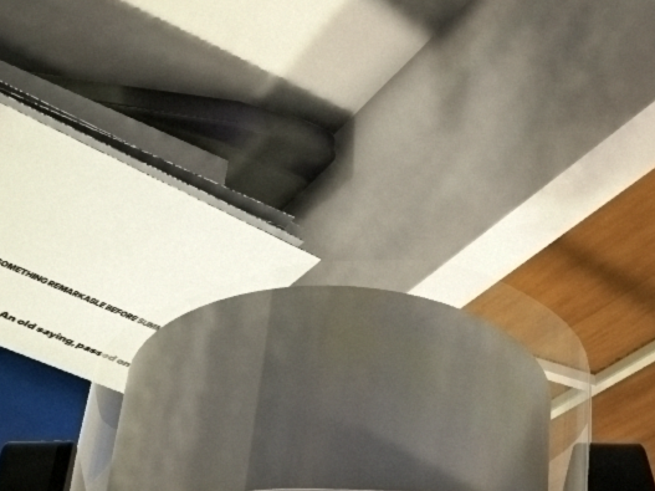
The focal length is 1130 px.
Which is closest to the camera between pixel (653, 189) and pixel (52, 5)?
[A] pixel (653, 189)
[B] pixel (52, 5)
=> B
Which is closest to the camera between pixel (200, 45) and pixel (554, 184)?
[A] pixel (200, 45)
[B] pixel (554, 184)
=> B
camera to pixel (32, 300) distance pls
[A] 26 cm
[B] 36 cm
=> A
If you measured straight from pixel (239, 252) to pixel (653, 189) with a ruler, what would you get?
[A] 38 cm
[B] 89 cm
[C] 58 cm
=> B
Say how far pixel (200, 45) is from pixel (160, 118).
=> 2 cm
